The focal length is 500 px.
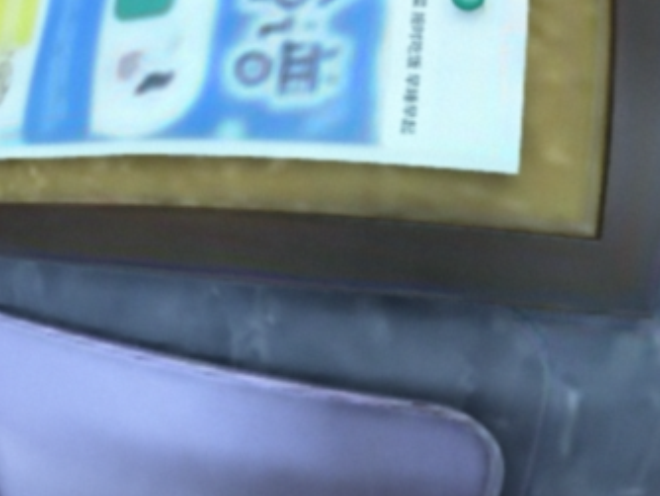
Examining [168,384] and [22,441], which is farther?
[22,441]

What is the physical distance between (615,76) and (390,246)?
0.094 metres

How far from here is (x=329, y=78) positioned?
16.2cm

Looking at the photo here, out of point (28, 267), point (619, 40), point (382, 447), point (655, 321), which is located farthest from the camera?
point (28, 267)

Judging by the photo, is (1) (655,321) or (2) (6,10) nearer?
(1) (655,321)

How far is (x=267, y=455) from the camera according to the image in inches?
8.11

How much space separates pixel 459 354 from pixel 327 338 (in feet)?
0.171

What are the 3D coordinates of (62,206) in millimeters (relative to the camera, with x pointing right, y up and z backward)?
(-114, 19, -193)

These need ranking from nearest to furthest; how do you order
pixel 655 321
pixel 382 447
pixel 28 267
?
pixel 655 321 < pixel 382 447 < pixel 28 267

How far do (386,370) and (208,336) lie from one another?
0.077 metres

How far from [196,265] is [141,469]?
123 mm

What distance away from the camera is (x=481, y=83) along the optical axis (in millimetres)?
150

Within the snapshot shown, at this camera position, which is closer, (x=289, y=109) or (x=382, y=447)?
(x=289, y=109)

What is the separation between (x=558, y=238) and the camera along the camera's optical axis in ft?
0.490

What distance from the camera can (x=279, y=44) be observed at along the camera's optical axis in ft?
0.541

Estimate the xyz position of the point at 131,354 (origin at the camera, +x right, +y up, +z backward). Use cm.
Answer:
(-8.4, -4.3, -19.7)

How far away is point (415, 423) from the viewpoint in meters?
0.187

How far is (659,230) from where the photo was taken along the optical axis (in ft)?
0.460

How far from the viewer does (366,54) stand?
15.8 cm

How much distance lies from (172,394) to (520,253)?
0.521 ft

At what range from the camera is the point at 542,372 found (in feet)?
0.580

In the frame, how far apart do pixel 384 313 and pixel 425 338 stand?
19mm

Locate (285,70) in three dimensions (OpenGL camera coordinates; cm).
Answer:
(-1.6, 6.1, -16.5)
